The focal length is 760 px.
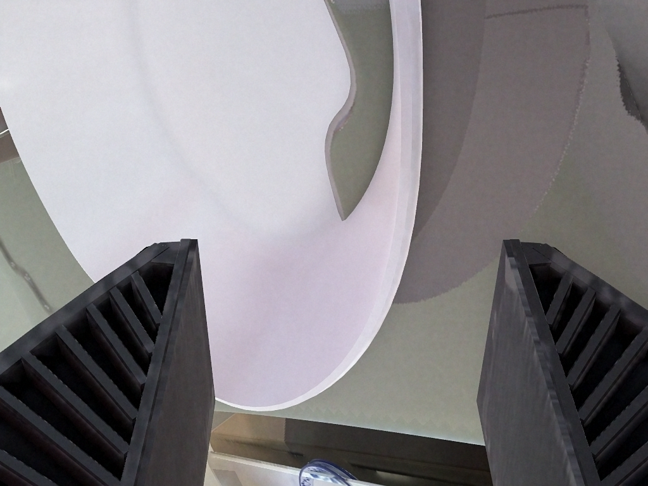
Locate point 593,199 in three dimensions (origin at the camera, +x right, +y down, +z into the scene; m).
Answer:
(0.043, -0.007, 0.122)

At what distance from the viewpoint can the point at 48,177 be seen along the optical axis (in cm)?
23.1

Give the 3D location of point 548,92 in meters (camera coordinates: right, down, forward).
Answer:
(0.036, -0.024, 0.120)

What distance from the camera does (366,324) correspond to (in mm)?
136

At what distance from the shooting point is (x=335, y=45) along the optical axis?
152 mm

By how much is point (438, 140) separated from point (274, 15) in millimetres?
48

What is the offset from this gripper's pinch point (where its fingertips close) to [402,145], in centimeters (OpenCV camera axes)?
(0.8, -2.2, 1.8)

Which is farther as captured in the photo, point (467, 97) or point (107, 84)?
point (107, 84)

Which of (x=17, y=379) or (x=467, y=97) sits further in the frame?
(x=467, y=97)

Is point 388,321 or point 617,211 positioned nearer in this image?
point 617,211

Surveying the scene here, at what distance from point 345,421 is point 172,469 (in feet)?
0.550

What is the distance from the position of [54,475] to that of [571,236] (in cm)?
9.4

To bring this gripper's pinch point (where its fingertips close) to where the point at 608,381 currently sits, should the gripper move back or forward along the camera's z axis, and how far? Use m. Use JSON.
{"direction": "back", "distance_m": 0.024}

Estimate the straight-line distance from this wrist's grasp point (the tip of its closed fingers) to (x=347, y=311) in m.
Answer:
0.069

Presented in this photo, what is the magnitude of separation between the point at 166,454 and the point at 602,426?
0.038m

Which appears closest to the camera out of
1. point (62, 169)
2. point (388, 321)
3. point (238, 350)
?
point (388, 321)

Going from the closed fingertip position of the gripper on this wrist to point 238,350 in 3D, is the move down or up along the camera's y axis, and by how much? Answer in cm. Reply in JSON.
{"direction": "down", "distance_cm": 2.1}

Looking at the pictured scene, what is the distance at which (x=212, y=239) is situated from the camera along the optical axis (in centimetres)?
21.9

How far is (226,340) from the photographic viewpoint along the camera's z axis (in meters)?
0.210

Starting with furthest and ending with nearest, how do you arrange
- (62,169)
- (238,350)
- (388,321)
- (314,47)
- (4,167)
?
(4,167), (62,169), (238,350), (388,321), (314,47)

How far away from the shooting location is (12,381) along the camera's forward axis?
0.222 feet

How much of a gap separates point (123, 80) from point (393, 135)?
103mm

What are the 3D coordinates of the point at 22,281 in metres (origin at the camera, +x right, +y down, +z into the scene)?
(-0.171, 0.022, 0.431)

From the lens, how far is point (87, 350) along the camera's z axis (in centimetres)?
7.2

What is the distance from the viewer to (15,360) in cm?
6.7

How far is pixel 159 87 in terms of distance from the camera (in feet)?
0.690
